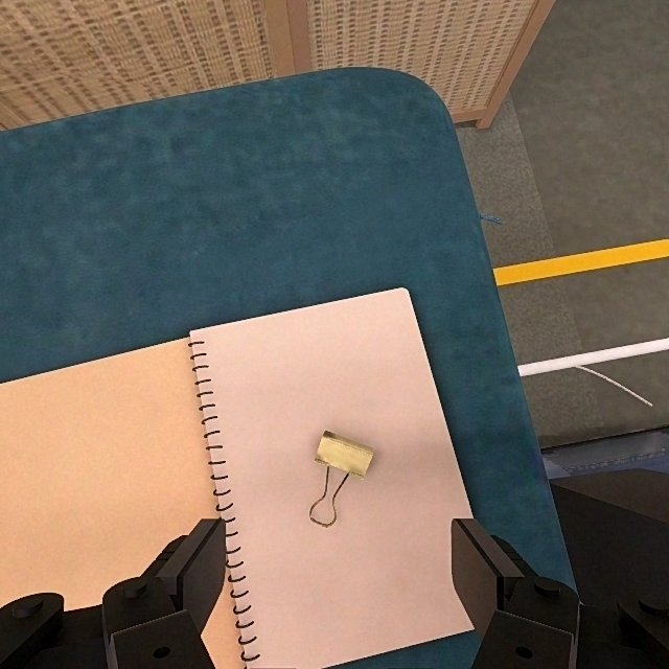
**How far does the gold binder clip at (350, 462) lie from the point of view of this shot? Tell me briefly.**
The camera sees the gold binder clip at (350, 462) at a depth of 10.1 in.

**What's the range from the camera to pixel (398, 92)? Tell me briefly.**
The estimated depth of pixel (398, 92) from the camera is 12.4 in.

**Tell me if pixel (165, 557) is farther away than pixel (438, 517).**
No.

